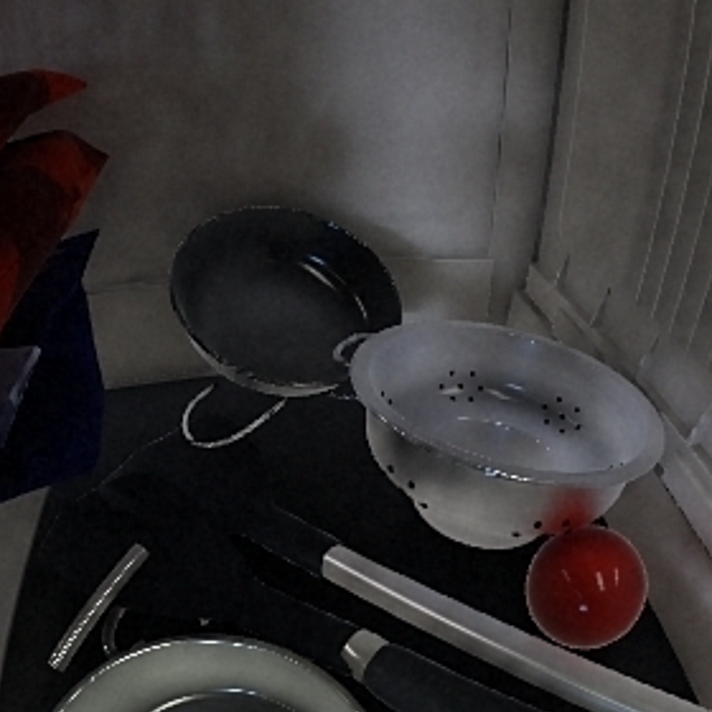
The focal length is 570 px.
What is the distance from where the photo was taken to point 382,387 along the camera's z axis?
0.197m

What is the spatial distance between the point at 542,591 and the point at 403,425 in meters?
0.062

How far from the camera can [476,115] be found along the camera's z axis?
24.3cm

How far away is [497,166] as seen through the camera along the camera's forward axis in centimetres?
25.7

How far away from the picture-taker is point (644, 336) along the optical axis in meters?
0.189

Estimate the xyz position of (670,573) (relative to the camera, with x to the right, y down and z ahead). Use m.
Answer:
(0.104, 0.068, 0.156)

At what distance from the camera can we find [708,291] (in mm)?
151

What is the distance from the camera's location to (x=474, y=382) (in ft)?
0.725

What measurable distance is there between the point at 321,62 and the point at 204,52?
4.9 cm

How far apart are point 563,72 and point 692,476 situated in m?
0.183

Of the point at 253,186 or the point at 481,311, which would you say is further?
the point at 481,311

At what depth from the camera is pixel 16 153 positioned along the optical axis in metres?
0.146

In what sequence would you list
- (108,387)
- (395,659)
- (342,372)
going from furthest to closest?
(108,387)
(342,372)
(395,659)

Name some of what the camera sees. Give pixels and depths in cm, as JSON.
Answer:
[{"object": "toy tomato", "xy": [591, 583], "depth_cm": 13.4}, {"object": "small frying pan", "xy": [280, 329], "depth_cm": 22.4}, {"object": "thin grey rod", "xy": [133, 560], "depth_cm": 15.4}, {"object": "small colander", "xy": [535, 420], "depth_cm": 21.1}, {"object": "black utensil", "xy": [446, 700], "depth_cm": 11.1}]

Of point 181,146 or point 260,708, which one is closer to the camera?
point 260,708

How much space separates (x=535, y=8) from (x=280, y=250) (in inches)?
6.21

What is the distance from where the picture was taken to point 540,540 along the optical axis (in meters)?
0.191

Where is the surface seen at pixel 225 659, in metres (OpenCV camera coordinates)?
(-0.037, 0.081, 0.136)
